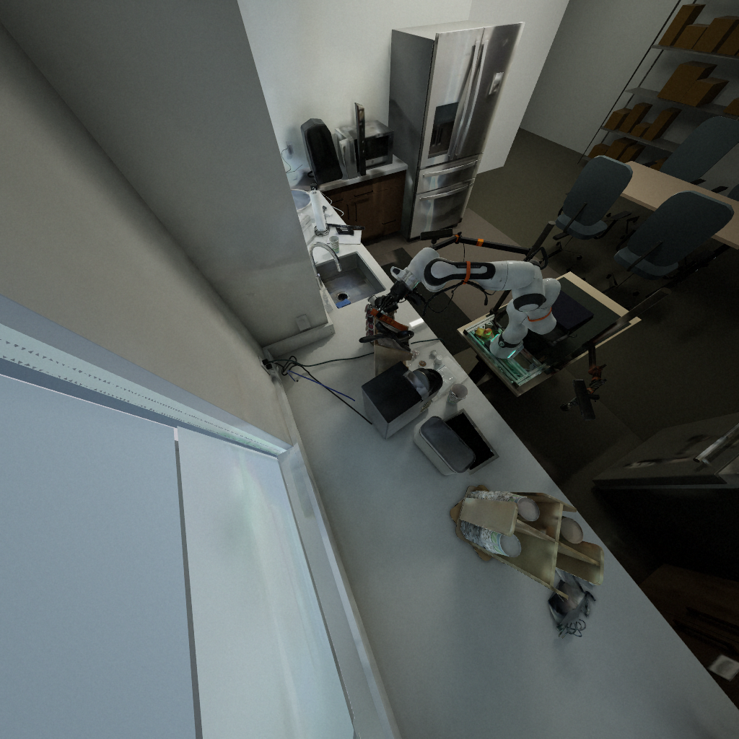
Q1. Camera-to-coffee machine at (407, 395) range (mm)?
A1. 946 millimeters

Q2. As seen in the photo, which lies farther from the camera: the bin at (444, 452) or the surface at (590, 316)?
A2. the surface at (590, 316)

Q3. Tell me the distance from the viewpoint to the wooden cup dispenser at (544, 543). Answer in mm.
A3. 623 millimeters

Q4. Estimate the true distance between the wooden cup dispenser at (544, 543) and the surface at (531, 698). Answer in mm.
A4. 653 millimeters

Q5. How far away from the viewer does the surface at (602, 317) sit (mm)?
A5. 1648 millimeters

